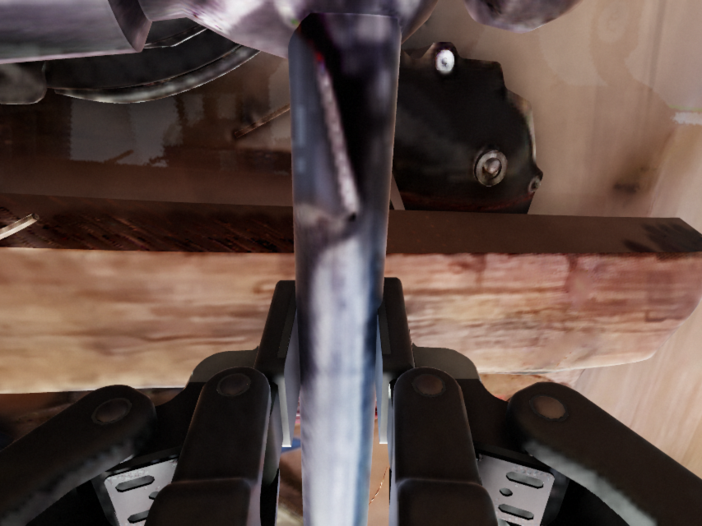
<question>Tell me the distance from the camera to the point at (241, 429).</question>
<answer>67 millimeters</answer>
<question>Tell me the distance from the camera to the point at (32, 410).</question>
<answer>239 millimeters</answer>
<question>Tell me the distance from the camera to the point at (17, 434).</question>
<answer>242 millimeters</answer>
<question>Tell me the distance from the camera to the point at (224, 24).</question>
<answer>76 millimeters</answer>
<question>Tell me the distance from the camera to the point at (27, 4).</question>
<answer>65 millimeters</answer>
<question>Tell me the distance from the camera to the point at (14, 3).</question>
<answer>65 millimeters</answer>
